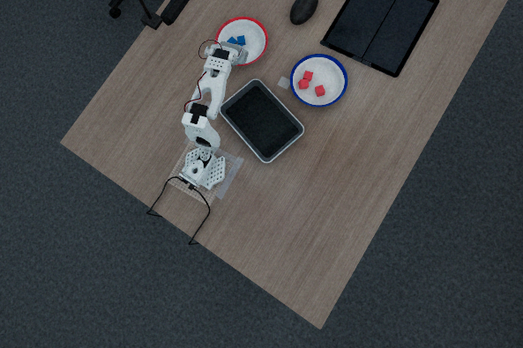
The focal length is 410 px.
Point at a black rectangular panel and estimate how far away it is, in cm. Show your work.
Pixel: (395, 26)
Edges: (344, 2), (417, 42)
Size in pixels = √((417 − 344)² + (42 − 2)²) = 83 px
True size ≈ 21.4 cm
Depth = focal length × true size ÷ size in pixels = 410 × 21.4 ÷ 83 = 105.7 cm
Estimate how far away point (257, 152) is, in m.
1.032
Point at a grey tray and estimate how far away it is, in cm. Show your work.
Pixel: (299, 125)
Edges: (237, 91), (286, 148)
Size in pixels = √((286 − 237)² + (148 − 91)²) = 75 px
True size ≈ 19.3 cm
Depth = focal length × true size ÷ size in pixels = 410 × 19.3 ÷ 75 = 105.5 cm
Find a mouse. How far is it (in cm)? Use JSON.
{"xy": [302, 13], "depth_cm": 110.2}
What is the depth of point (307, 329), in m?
1.581
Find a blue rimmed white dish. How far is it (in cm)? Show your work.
Pixel: (335, 77)
Edges: (290, 80), (347, 80)
Size in pixels = 347 − 290 = 57 px
True size ≈ 14.1 cm
Depth = focal length × true size ÷ size in pixels = 410 × 14.1 ÷ 57 = 101.4 cm
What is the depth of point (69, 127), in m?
1.947
